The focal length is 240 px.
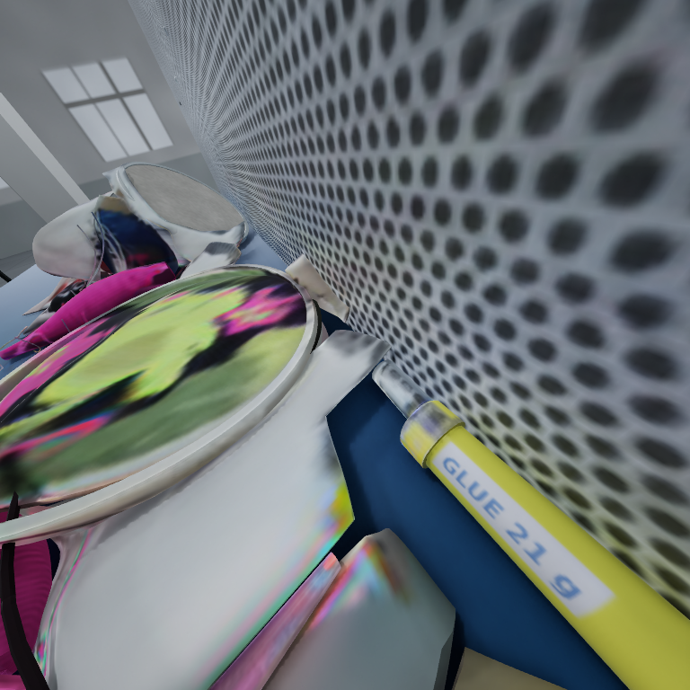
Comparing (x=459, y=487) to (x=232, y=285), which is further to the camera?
(x=232, y=285)

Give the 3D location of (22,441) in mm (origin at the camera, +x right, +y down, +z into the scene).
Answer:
(-160, 48, 117)

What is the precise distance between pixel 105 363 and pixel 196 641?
0.158 m

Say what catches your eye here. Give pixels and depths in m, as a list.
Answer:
- small translucent cylinder [401, 383]: 0.139 m
- yellow glue stick [554, 565]: 0.073 m

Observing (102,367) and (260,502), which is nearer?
(260,502)

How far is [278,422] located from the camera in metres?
0.127

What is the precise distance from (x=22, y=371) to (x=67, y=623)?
0.617ft

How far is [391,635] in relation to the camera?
0.073 metres

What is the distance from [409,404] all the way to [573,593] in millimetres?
79

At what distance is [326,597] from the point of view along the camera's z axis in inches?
3.24

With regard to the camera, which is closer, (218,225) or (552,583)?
(552,583)

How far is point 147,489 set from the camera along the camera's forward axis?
10.5cm

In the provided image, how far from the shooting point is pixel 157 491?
0.360ft

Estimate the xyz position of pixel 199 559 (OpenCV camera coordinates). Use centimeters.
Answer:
(-5.5, 8.1, 8.9)

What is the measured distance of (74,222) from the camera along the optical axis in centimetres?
32.3

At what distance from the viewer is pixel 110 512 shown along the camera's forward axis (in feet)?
0.339

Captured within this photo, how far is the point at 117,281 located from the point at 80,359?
8.55 inches

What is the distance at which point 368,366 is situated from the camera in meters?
0.146
